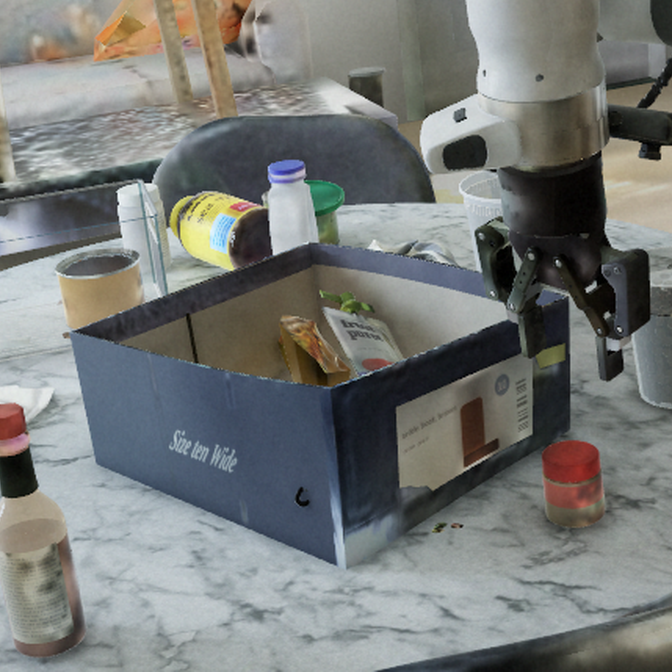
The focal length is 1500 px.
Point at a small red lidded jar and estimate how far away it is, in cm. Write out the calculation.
Pixel: (575, 497)
Edges: (545, 501), (604, 496)
Span in pixels = √((604 − 545)² + (501 − 496)²) = 59 px
True span ≈ 4.4 cm
Depth = focal length × true span ÷ span in pixels = 1500 × 4.4 ÷ 59 = 111.9 cm
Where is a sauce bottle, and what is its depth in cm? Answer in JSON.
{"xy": [43, 613], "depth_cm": 99.9}
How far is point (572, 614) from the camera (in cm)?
102.0
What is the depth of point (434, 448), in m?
1.142
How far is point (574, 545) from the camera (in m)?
1.104
